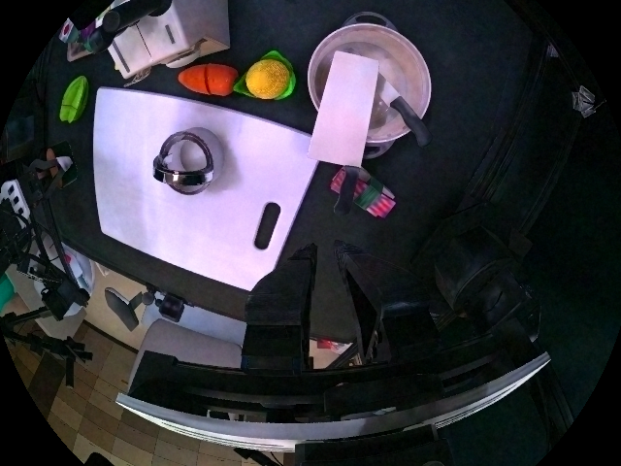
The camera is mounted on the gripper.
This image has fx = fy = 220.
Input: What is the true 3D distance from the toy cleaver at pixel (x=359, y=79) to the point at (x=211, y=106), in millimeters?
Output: 168 mm.
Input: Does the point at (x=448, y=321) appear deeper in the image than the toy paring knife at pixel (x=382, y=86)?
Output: Yes.
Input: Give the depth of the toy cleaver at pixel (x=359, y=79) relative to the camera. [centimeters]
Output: 15.8 cm.
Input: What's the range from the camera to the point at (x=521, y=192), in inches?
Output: 10.6 in.
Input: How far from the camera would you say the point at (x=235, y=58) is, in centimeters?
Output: 18.9 cm.
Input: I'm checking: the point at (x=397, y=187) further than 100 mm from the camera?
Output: Yes.
